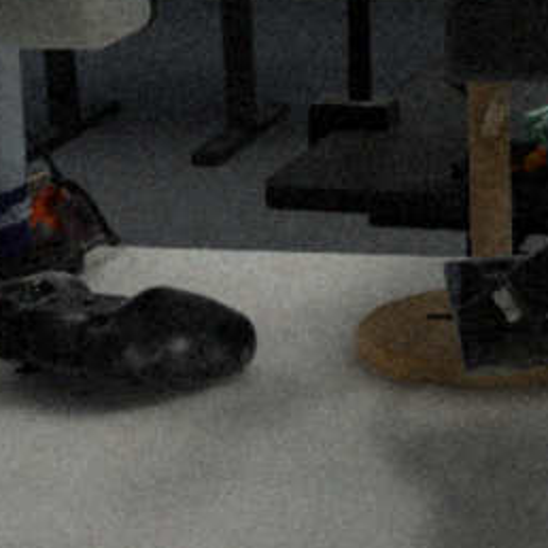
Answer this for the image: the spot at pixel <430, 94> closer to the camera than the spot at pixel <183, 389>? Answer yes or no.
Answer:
no
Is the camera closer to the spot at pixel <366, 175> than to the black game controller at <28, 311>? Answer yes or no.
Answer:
no
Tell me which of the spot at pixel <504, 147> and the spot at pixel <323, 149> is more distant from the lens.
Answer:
spot at pixel <323, 149>
